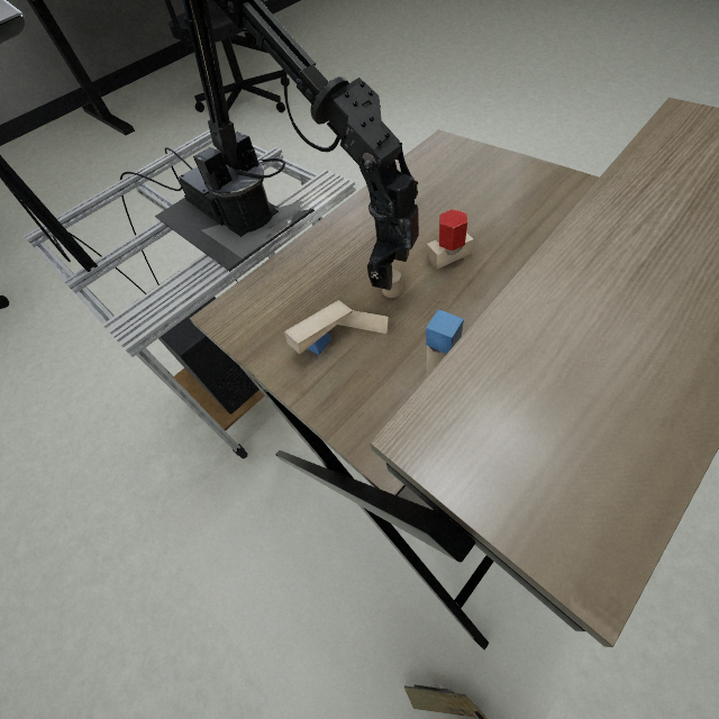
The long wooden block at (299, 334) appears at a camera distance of 20 inches.
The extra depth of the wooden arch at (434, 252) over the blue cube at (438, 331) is 8 inches.
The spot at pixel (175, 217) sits 30 inches from the camera.
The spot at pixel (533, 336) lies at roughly 14 inches from the camera.
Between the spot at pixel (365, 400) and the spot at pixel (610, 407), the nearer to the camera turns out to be the spot at pixel (610, 407).
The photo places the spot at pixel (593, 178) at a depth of 27 inches.
